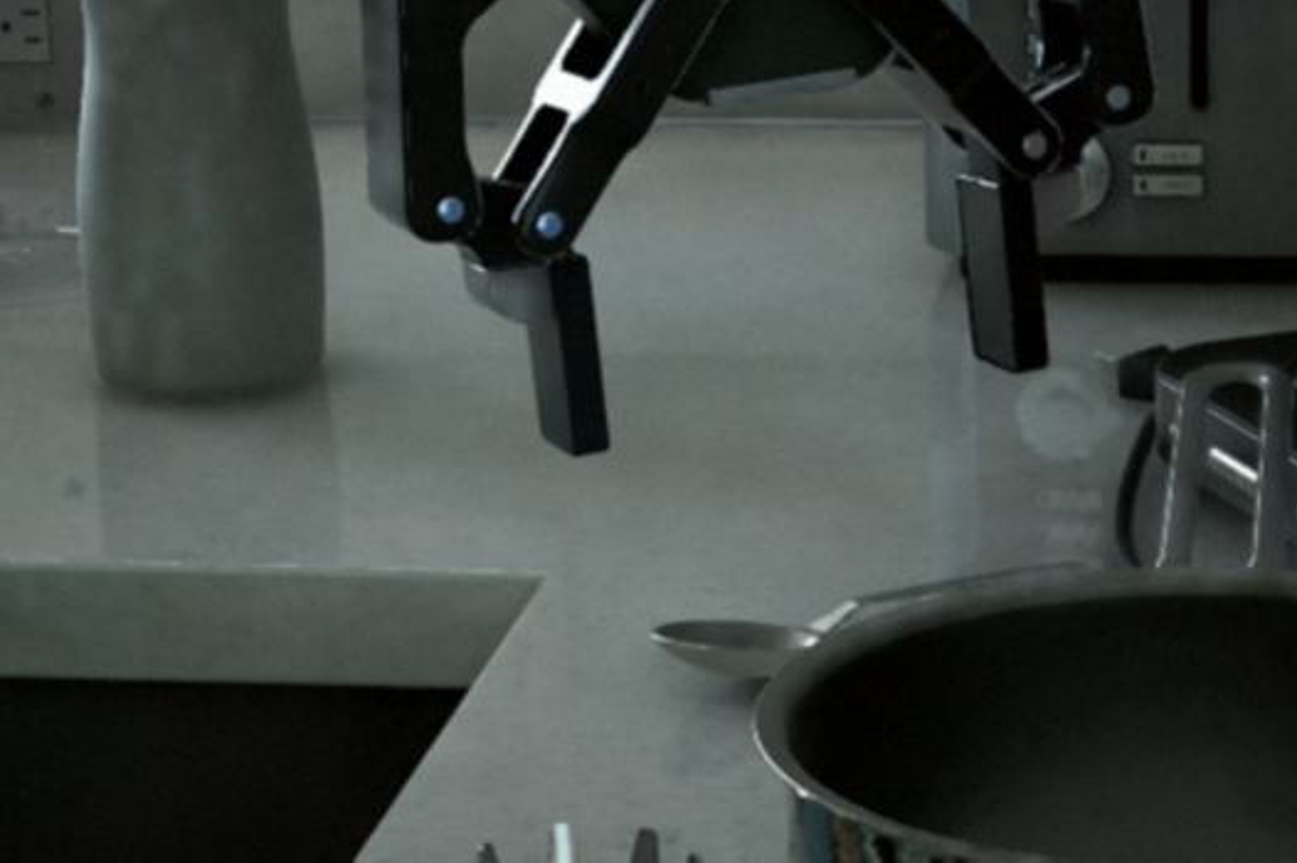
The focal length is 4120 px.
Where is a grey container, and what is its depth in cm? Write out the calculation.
Position in the image: (159, 277)
Edge pixels: (79, 157), (313, 142)
Apparent span = √((313 - 79)² + (157 - 142)²) = 234 px
Real span ≈ 8.0 cm
Depth = focal length × real span / apparent span = 4120 × 8.0 / 234 = 140.9 cm
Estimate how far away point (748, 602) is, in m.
1.202
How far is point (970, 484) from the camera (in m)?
1.310
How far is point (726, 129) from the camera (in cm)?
183.5
